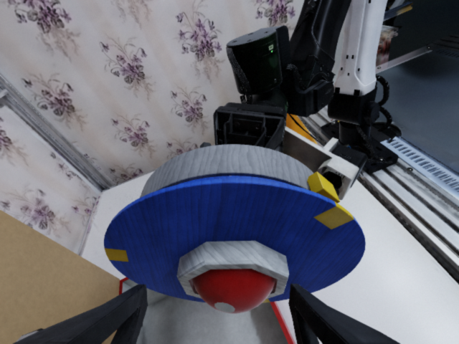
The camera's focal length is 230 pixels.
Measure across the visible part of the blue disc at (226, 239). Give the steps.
Real size ≈ 15.9 cm
Opposite edges: (104, 245), (364, 234)
Size in pixels = √((364 − 104)² + (245 − 234)²) = 260 px
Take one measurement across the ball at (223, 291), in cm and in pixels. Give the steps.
Real size ≈ 4.9 cm
Opposite edges: (196, 291), (271, 291)
Size in pixels = 271 − 196 = 75 px
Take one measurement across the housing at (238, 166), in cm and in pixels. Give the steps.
Real size ≈ 9.8 cm
Opposite edges: (155, 170), (303, 164)
Size in pixels = √((303 − 155)² + (170 − 164)²) = 148 px
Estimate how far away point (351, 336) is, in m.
0.08
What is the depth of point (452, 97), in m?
0.56
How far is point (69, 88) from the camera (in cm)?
63.6
